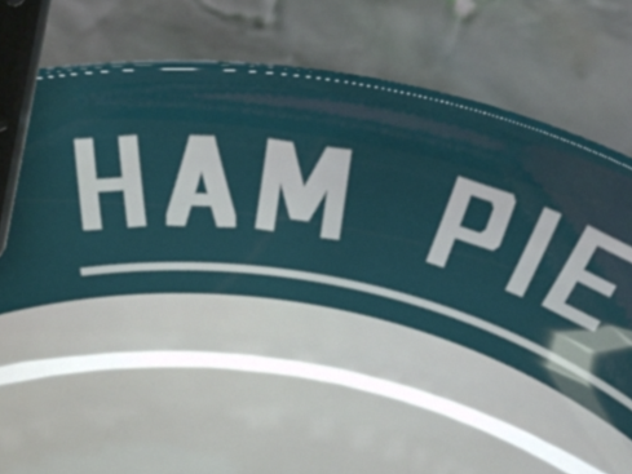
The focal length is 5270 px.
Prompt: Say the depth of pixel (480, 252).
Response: 23.0 in.

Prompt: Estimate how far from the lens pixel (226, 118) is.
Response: 23.2 in.

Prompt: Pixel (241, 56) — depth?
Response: 24.4 in.

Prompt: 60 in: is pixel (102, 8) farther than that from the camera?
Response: No.

